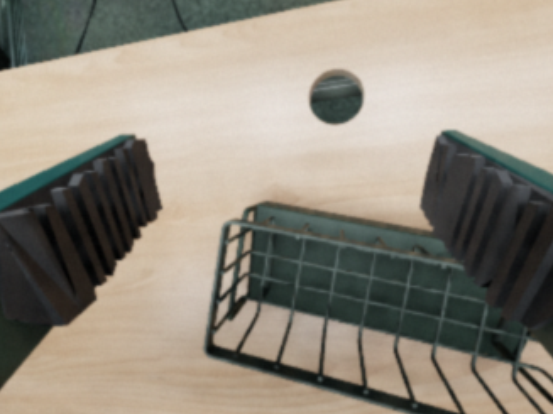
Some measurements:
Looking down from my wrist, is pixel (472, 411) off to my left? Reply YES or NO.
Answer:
NO
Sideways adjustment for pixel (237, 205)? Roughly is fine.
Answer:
Left: 5 cm
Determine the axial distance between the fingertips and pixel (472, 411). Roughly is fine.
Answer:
Around 6 cm
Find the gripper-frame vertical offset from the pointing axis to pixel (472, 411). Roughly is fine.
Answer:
Down: 25 cm
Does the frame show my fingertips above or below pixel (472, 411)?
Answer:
Above
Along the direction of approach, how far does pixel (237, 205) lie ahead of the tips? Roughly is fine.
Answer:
Around 16 cm
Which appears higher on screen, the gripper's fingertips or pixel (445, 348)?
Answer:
The gripper's fingertips
